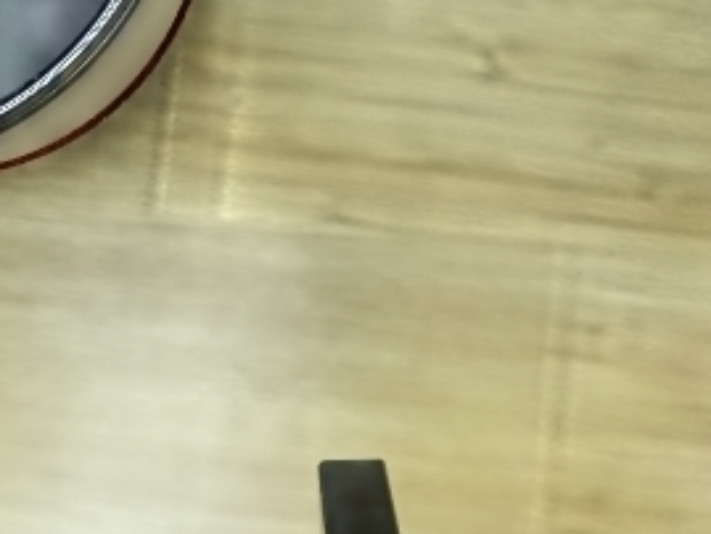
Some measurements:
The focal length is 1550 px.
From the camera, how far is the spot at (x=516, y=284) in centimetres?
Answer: 33.7 cm
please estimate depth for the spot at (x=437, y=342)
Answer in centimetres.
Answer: 33.6 cm
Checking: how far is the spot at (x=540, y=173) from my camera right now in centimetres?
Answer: 33.6 cm
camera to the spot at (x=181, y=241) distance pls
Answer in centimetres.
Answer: 33.2 cm
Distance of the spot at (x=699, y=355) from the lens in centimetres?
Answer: 34.0 cm
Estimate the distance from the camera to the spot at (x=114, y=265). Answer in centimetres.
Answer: 33.1 cm
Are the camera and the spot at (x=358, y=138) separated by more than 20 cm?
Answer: yes
